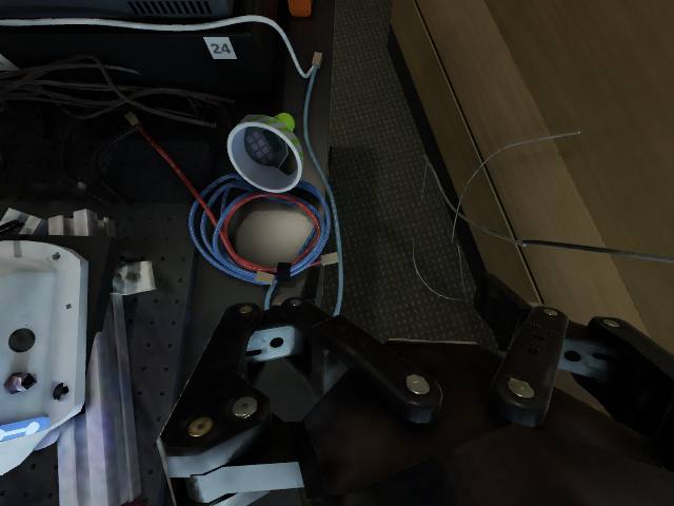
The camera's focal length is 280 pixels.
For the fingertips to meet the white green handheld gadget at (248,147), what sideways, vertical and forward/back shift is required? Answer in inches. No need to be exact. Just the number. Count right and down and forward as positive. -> -6, -3, 9
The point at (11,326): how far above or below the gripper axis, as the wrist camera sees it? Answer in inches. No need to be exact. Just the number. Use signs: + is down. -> 3
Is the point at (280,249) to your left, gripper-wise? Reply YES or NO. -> YES
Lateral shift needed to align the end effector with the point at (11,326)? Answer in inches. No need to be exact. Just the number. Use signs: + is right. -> -12
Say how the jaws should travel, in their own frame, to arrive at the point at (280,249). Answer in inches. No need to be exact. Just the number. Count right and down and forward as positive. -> -4, 2, 7
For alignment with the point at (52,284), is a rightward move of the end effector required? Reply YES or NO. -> NO
